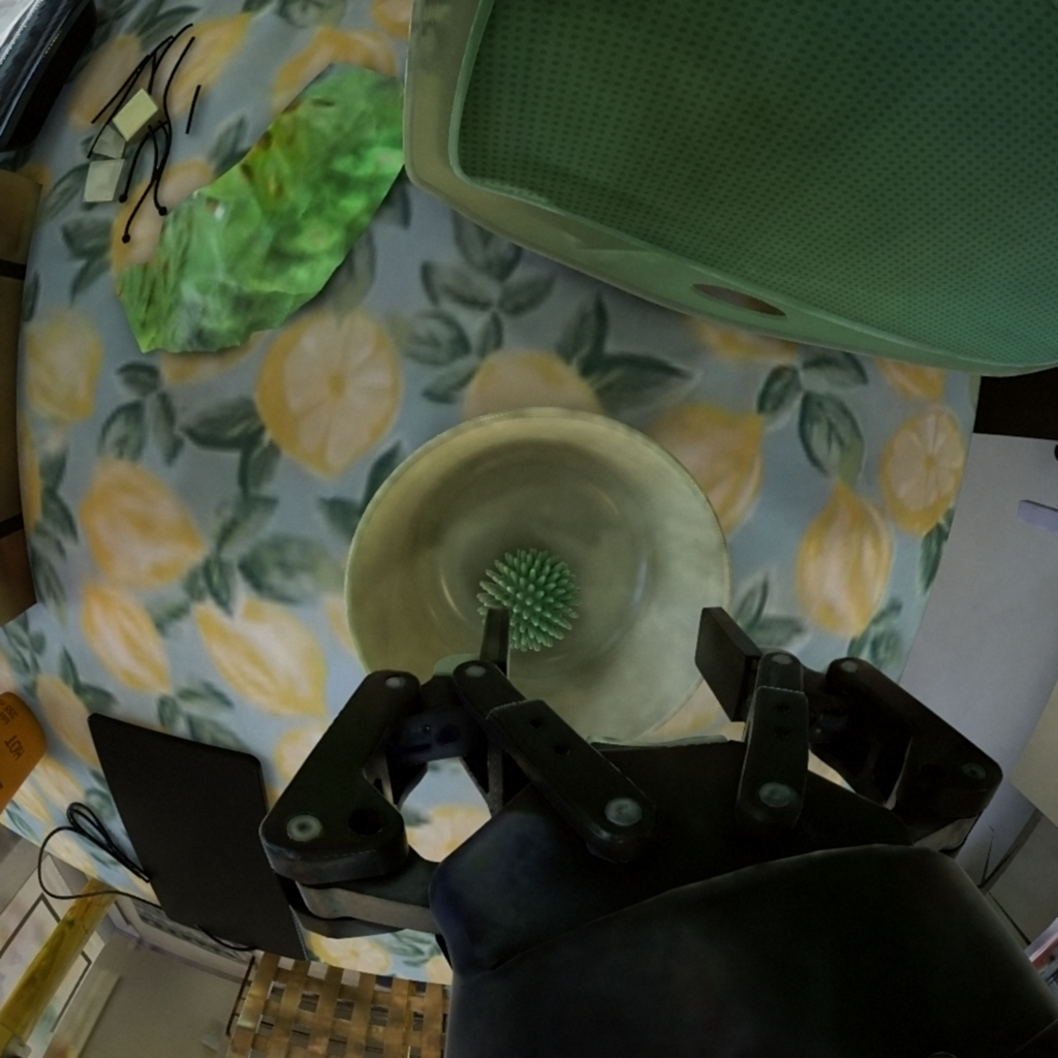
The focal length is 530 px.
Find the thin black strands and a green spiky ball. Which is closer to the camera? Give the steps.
Thin black strands: pixel (158, 174), depth ~ 18.7 cm
Green spiky ball: pixel (527, 589), depth ~ 21.0 cm
Depths: 18.7 < 21.0
Answer: thin black strands
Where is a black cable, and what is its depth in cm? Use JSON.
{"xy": [136, 872], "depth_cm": 30.2}
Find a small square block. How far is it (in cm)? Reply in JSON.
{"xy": [107, 187], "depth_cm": 18.3}
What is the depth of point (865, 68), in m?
0.067
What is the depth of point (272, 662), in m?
0.259
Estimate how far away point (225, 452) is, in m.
0.230
